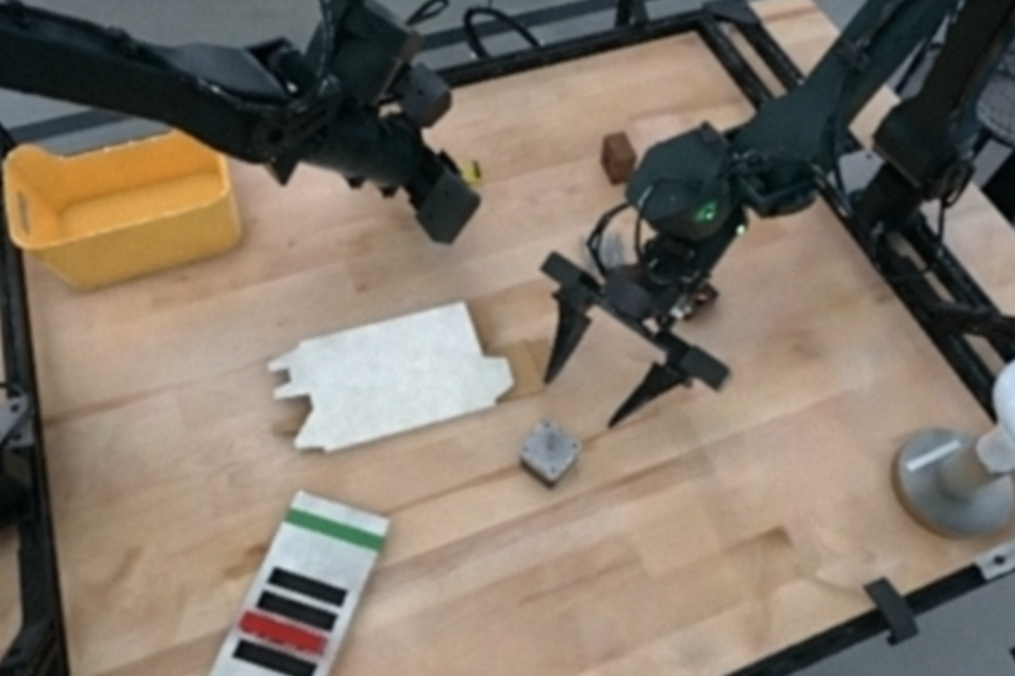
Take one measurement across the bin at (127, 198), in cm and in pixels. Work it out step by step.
Real size ≈ 20.5 cm
Edges: (8, 222), (233, 197)
Size in the image = √((233 − 8)² + (222 − 197)²) = 226 px
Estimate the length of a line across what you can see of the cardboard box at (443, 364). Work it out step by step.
Real size ≈ 23.1 cm
Edges: (311, 397), (546, 339)
Size in the image = √((546 − 311)² + (397 − 339)²) = 242 px
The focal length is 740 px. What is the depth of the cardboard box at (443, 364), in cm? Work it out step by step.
Depth = focal length × real size ÷ size in the image = 740 × 23.1 ÷ 242 = 70.6 cm
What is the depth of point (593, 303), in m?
0.63
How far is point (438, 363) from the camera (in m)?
0.70
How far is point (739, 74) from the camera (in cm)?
92.1
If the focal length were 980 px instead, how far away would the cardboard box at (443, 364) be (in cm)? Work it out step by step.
Depth = focal length × real size ÷ size in the image = 980 × 23.1 ÷ 242 = 93.5 cm
